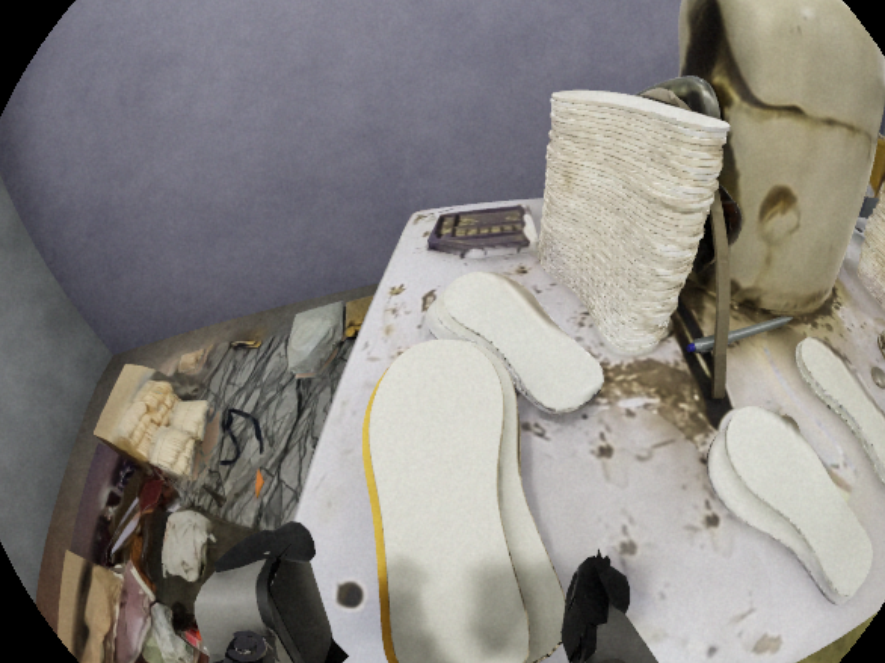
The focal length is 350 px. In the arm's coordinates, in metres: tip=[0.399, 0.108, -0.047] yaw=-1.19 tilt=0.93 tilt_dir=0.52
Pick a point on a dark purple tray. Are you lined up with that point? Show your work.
Dark purple tray: at (508, 230)
Going straight down, the gripper lands at: (462, 580)
Gap right in the picture ≈ 0.047 m
Gap up in the picture ≈ 0.355 m
Picture right, in the arm's axes = (cos(yaw), sin(yaw)) = (cos(-1.19), sin(-1.19)) = (0.372, -0.928)
Picture up, in the arm's axes = (-sin(yaw), cos(yaw)) = (0.928, 0.372)
Move = gap right · picture right + gap up · picture up = 0.047 · (0.372, -0.928) + 0.355 · (0.928, 0.372) = (0.347, 0.088) m
Target = tip + move = (0.399, 0.108) + (0.347, 0.088) = (0.746, 0.196) m
Distance to move = √(0.347² + 0.088²) = 0.358 m
Lined up (within 0.02 m)? 0.358 ≥ 0.02, so no
